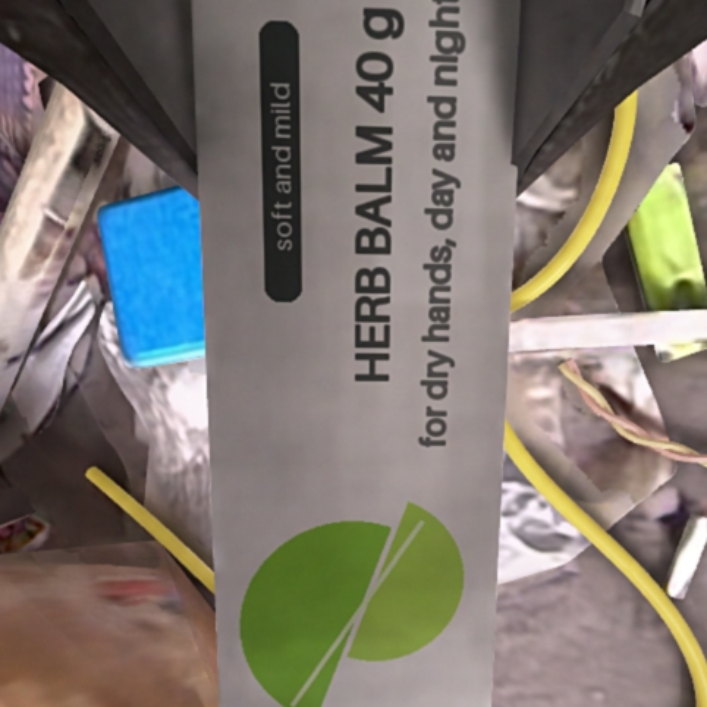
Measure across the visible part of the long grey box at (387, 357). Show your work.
Physical span ≈ 4.5 cm
Opposite edges: (205, 357), (507, 357)
Apparent span = 507 - 205 = 302 px
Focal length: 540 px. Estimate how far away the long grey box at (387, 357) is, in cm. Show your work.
Depth = focal length · physical span / apparent span = 540 · 4.5 / 302 = 8.0 cm
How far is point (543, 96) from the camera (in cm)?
6.5
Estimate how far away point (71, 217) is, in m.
0.266
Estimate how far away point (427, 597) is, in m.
0.089
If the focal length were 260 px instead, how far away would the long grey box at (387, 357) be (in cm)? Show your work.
Depth = focal length · physical span / apparent span = 260 · 4.5 / 302 = 3.9 cm
